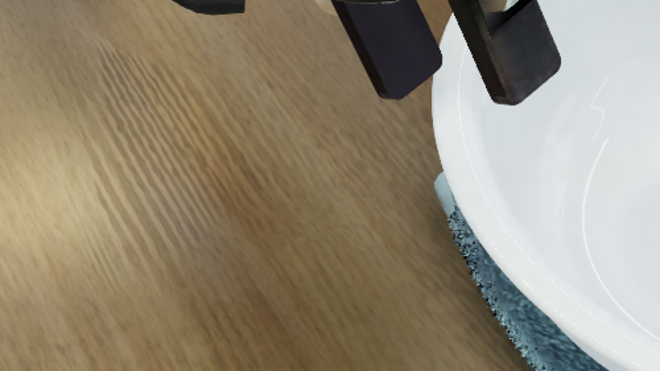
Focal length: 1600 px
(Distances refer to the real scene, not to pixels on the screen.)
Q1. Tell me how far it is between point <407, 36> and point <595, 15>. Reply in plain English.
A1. ~4.7 inches

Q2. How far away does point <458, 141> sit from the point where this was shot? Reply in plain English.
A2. I'd say 18.5 inches.

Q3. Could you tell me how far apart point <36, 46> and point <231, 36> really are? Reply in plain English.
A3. It's about 3.1 inches.

